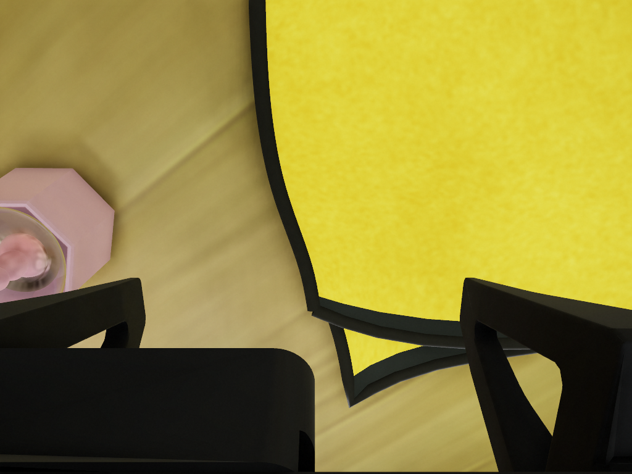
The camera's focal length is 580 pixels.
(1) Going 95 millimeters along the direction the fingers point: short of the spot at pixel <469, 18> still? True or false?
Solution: False.
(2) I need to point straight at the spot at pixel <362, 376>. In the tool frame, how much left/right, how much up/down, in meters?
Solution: It's 0.023 meters to the right and 0.071 meters down.
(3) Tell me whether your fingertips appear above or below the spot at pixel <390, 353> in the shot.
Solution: The fingertips appear above the spot at pixel <390, 353> in the shot.
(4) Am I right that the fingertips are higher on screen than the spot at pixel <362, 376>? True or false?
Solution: True.
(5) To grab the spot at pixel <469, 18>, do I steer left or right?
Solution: Looks like right.
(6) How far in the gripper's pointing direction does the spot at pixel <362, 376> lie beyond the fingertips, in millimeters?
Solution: It's 59 millimeters.
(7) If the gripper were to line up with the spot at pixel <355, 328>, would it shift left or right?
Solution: I'm going with right.
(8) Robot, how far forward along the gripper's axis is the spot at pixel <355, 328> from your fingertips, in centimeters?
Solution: Around 5.1 centimeters forward.
